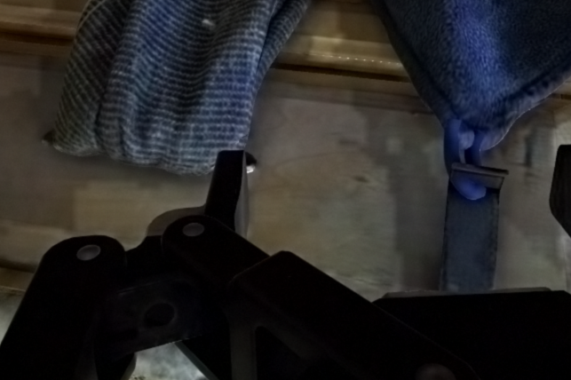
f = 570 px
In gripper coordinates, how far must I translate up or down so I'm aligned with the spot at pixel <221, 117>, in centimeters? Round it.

3 cm down.

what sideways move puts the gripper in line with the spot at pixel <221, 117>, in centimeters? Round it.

7 cm left.

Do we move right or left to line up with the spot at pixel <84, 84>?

Left.

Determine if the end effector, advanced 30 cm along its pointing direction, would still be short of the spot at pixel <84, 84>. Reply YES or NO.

NO.

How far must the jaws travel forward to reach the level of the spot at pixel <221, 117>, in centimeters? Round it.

Roughly 12 cm.

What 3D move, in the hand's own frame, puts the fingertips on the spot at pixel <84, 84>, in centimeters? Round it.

14 cm left, then 2 cm down, then 14 cm forward.

